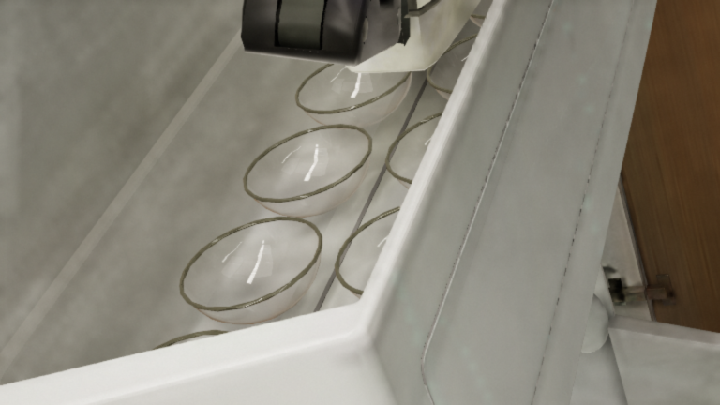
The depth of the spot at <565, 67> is 34 cm.
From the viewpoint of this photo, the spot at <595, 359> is 73 cm away.
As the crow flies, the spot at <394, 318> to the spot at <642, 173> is 172 cm.
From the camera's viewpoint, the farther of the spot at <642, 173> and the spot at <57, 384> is the spot at <642, 173>.
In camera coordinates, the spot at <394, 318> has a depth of 22 cm.
